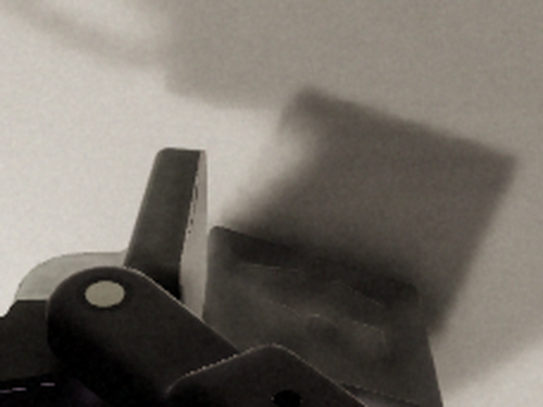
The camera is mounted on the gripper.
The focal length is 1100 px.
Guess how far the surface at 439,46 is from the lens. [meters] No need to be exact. Approximately 0.25 m.
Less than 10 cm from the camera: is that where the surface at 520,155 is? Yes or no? No
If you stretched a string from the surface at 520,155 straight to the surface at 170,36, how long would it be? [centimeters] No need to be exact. The distance is about 9 cm.
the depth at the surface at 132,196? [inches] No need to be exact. Somewhere near 11 in.
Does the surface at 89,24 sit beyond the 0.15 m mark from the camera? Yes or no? Yes
